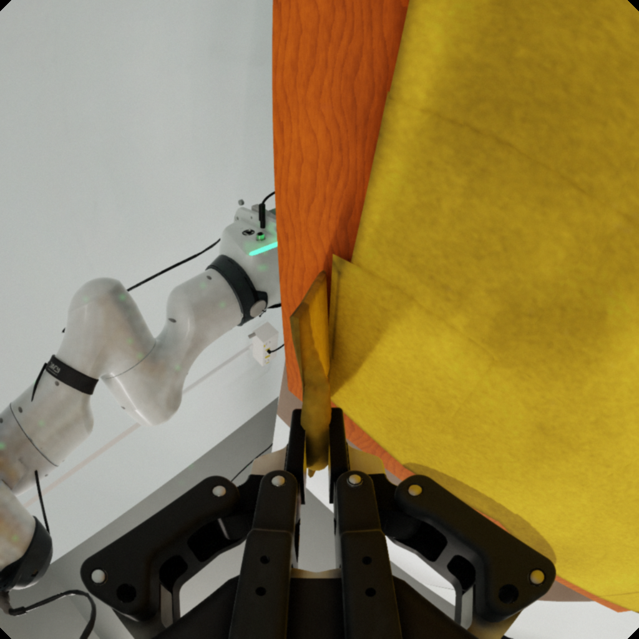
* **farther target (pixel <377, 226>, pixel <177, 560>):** Pixel <377, 226>
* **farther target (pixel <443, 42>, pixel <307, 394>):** Pixel <307, 394>
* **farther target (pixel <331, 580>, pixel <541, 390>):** Pixel <541, 390>
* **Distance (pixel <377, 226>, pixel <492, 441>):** 11.8 cm
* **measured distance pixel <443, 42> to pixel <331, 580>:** 15.3 cm
